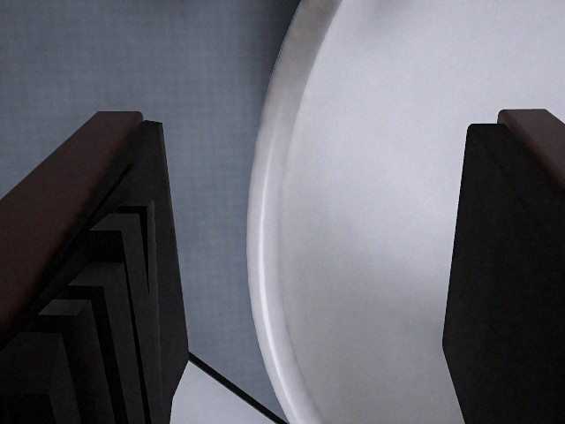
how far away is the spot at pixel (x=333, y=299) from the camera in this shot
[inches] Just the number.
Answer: 4.4
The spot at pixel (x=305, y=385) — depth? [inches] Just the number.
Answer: 3.2
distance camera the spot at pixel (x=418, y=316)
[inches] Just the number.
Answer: 5.0
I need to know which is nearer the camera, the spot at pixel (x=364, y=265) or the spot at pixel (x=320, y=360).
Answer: spot at pixel (x=320, y=360)
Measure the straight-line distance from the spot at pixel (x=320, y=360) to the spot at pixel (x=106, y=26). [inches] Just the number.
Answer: 2.7
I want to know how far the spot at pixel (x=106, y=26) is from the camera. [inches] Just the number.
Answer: 4.5
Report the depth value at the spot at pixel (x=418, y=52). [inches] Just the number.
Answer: 4.6
